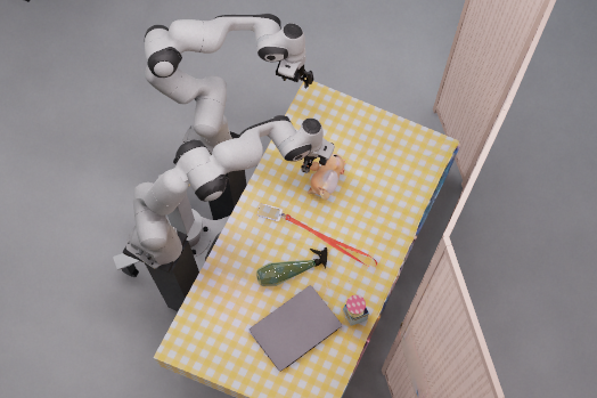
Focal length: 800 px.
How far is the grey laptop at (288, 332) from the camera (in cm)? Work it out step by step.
Actual span ≈ 30.5 cm
Edges: (264, 351), (326, 304)
Apparent span = √((326 - 264)² + (351 - 304)²) = 78 px
Depth = focal length · actual span / apparent span = 800 · 30.5 / 78 = 312.8 cm
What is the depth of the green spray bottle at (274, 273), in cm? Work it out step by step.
Actual span ≈ 20.6 cm
Edges: (256, 275), (306, 271)
Apparent span = √((306 - 256)² + (275 - 271)²) = 50 px
Depth = focal length · actual span / apparent span = 800 · 20.6 / 50 = 329.6 cm
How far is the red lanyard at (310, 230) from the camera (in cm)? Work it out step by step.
Actual span ≈ 48.1 cm
Edges: (258, 207), (363, 255)
Apparent span = √((363 - 258)² + (255 - 207)²) = 115 px
Depth = focal length · actual span / apparent span = 800 · 48.1 / 115 = 334.6 cm
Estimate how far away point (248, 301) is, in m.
3.159
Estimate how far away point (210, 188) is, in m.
2.650
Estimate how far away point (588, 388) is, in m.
3.807
